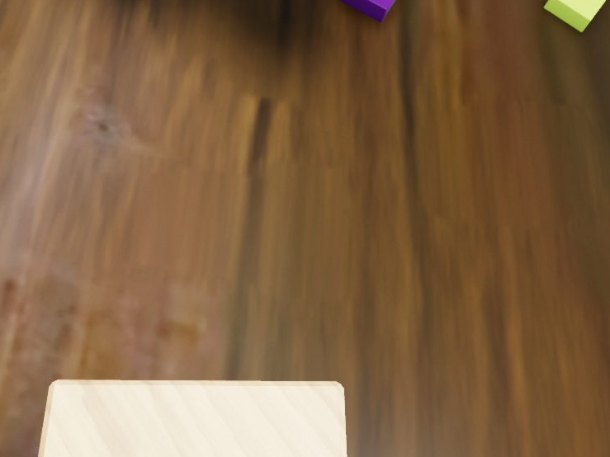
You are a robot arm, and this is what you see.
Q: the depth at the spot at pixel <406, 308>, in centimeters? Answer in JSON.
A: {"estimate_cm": 35.0}
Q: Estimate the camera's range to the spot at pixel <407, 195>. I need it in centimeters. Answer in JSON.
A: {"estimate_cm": 37.8}
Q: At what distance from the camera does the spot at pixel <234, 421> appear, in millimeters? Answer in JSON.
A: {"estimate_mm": 100}
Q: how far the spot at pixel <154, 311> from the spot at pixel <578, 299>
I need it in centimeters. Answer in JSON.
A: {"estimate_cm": 20.2}
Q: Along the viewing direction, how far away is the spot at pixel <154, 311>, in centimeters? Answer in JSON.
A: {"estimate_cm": 32.5}
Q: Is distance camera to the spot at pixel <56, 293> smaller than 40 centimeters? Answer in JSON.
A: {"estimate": true}
